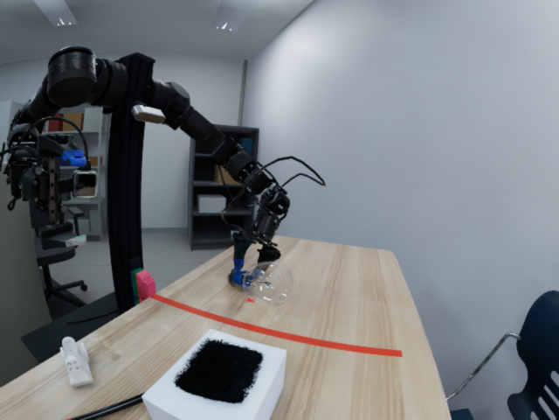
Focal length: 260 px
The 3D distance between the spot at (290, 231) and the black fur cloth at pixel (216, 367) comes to 1979 mm.
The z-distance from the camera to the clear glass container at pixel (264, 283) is 512 mm.
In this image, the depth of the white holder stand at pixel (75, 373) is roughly 228 mm.
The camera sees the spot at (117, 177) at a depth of 495 mm.
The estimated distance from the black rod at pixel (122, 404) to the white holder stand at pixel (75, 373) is 78 mm.
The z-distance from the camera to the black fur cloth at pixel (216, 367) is 259 mm.
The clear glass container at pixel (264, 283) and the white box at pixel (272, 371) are 248 mm apart.
